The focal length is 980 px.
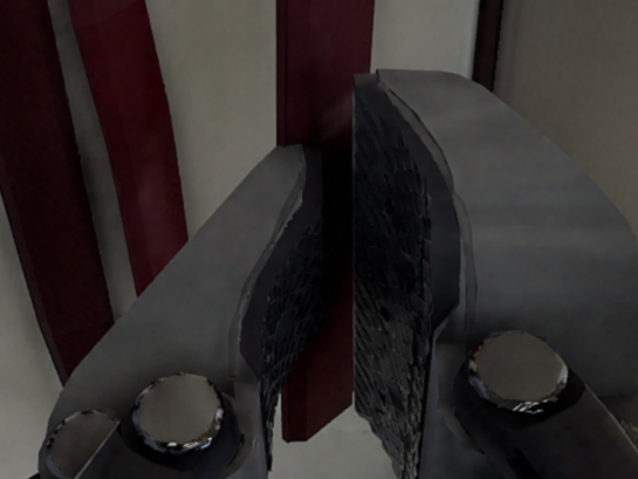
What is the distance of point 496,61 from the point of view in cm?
16.9

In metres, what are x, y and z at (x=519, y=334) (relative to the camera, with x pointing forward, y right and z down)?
(0.082, 0.017, 0.008)

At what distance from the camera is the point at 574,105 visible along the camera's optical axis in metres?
0.18

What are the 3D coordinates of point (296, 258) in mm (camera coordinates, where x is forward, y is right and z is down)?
(109, -2, 2)

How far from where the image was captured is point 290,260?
0.352 feet

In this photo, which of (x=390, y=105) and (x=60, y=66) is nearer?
(x=390, y=105)

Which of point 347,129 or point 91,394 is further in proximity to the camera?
point 347,129

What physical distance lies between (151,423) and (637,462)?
0.128 feet

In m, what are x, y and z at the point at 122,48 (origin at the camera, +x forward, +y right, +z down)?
(0.158, -0.032, -0.031)

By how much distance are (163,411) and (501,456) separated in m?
0.03

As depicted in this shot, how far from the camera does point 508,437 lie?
0.254 ft

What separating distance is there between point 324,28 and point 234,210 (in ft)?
0.07

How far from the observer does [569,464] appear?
0.242 ft

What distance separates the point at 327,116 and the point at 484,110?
0.094ft

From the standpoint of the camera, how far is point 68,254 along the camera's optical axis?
7.38 inches

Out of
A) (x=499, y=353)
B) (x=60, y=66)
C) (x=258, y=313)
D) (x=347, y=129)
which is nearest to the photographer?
(x=499, y=353)

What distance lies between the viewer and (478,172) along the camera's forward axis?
88 mm

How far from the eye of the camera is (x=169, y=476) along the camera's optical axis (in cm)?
8.0

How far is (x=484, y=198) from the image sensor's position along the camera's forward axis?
0.285ft

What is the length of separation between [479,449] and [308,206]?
3.9cm

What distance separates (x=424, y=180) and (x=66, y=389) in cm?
4.1

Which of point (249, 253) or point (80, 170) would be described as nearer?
point (249, 253)

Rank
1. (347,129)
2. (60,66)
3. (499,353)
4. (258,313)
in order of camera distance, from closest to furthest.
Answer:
(499,353) → (258,313) → (347,129) → (60,66)
